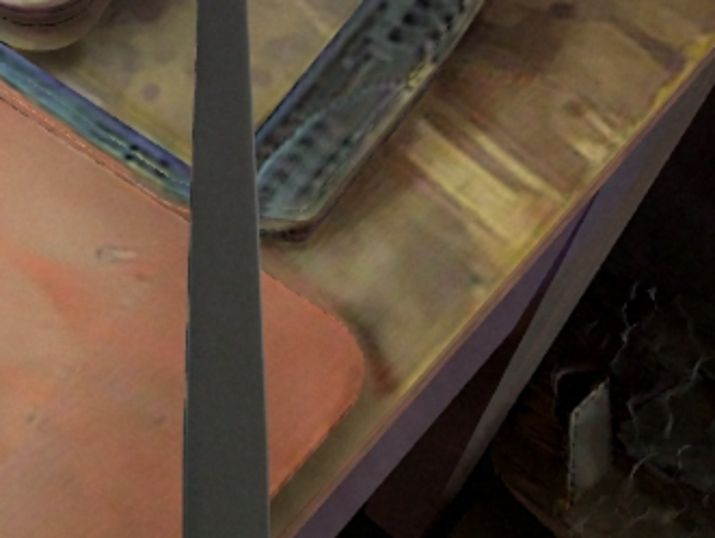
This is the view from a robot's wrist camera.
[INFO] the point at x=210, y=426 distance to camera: 12.1cm.
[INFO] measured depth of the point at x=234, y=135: 13.9cm.
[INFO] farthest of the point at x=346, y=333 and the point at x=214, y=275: The point at x=346, y=333.
